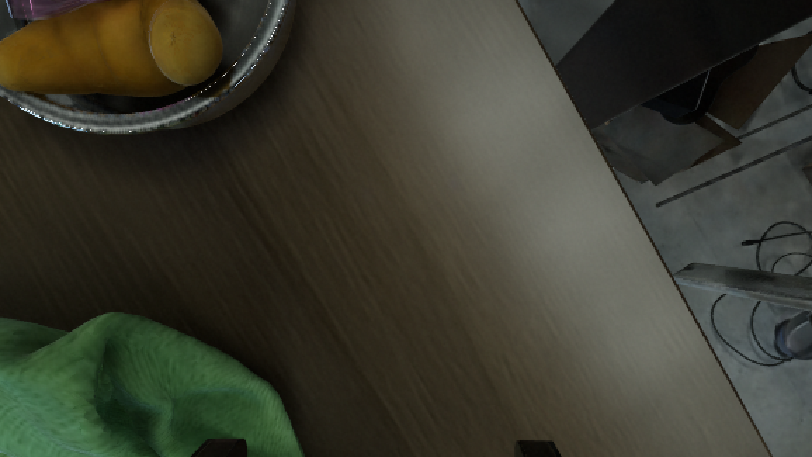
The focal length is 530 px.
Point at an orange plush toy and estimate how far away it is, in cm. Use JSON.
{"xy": [113, 47], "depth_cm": 14.1}
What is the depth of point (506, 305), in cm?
18.2
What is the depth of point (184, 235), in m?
0.178
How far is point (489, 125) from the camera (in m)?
0.176
